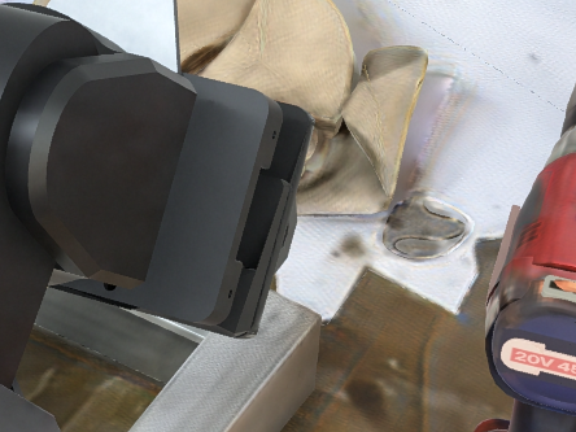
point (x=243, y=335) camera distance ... 58 centimetres
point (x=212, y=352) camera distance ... 89 centimetres
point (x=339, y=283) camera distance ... 100 centimetres
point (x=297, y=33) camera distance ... 100 centimetres
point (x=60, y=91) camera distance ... 47 centimetres
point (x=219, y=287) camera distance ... 55 centimetres
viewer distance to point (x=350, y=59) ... 101 centimetres
